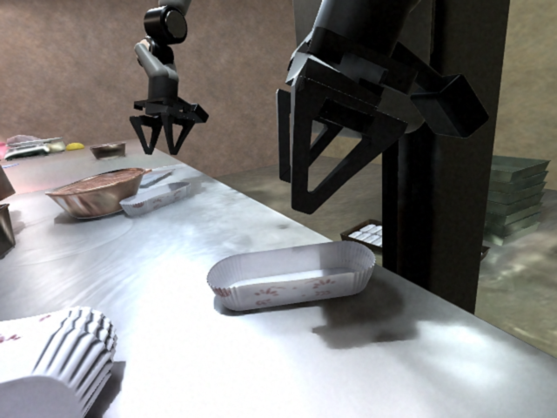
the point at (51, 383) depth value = 159mm
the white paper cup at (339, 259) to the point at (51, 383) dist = 239mm
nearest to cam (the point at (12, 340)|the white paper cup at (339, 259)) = The point at (12, 340)
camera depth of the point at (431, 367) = 190mm
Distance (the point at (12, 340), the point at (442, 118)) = 313mm
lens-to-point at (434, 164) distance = 394mm
